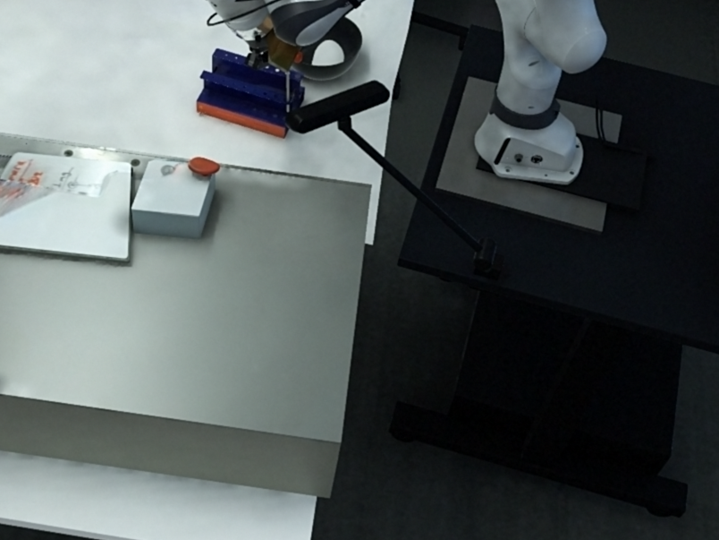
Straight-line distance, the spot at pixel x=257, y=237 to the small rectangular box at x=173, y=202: fifteen centimetres.
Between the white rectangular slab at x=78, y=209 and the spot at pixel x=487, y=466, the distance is one hundred forty-three centimetres.
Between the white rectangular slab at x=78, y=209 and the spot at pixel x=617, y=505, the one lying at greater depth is the spot at pixel x=617, y=505.
